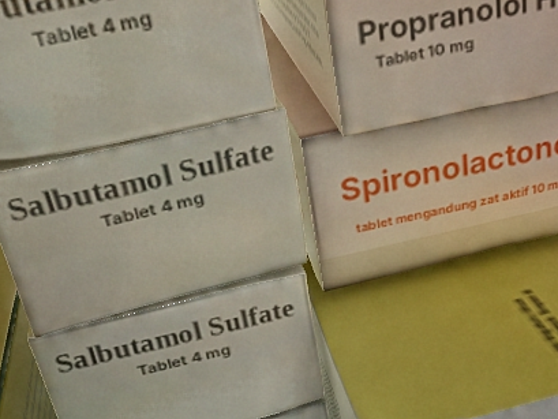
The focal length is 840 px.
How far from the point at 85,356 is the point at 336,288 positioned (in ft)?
0.180

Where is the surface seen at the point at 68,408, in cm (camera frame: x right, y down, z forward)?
(-4.3, 4.1, 17.7)

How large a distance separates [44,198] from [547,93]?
3.93 inches

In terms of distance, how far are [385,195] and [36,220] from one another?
7.0cm

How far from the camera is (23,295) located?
0.163 metres

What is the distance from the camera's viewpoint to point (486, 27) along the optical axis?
6.32 inches

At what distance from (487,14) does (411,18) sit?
1.5cm

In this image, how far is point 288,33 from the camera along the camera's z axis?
0.683 feet

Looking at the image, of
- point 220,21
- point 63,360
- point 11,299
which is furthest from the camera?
point 11,299

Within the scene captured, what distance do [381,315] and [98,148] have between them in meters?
0.066

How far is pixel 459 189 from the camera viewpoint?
7.08 inches

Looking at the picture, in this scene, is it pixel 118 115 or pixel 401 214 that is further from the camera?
pixel 401 214

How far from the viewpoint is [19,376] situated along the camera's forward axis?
210mm

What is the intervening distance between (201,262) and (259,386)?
0.034m

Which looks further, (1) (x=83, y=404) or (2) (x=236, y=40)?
(1) (x=83, y=404)

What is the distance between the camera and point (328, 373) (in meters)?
0.184

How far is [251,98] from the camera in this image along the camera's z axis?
15.5 centimetres

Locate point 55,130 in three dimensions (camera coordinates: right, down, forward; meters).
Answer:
(-0.039, -0.014, 0.151)

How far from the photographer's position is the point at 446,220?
18.3cm

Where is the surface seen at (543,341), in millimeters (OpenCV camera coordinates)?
(51, 25, 159)

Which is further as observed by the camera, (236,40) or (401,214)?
(401,214)

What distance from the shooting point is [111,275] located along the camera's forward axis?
6.51 inches

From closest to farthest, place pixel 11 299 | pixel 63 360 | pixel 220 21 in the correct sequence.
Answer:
pixel 220 21 → pixel 63 360 → pixel 11 299
